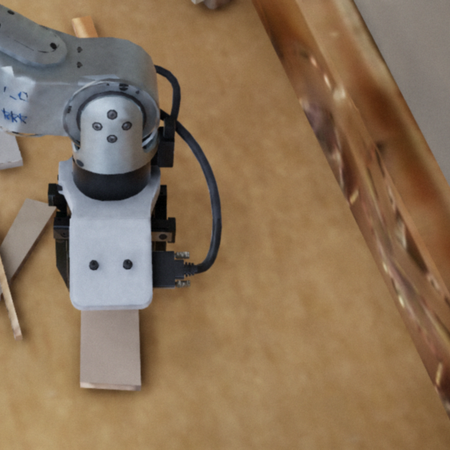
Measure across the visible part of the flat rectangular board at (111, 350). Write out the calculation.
Real size ≈ 4.0 cm
Edge pixels: (80, 350), (139, 350)
Size in the image = 139 − 80 = 59 px
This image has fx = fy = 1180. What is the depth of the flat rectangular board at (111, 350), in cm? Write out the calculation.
Depth = focal length × real size ÷ size in the image = 1180 × 4.0 ÷ 59 = 80.0 cm
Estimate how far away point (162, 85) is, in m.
0.951
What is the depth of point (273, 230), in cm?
88.0
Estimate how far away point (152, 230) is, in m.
0.750
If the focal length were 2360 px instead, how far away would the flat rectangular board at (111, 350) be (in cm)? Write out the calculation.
Depth = focal length × real size ÷ size in the image = 2360 × 4.0 ÷ 59 = 160.0 cm
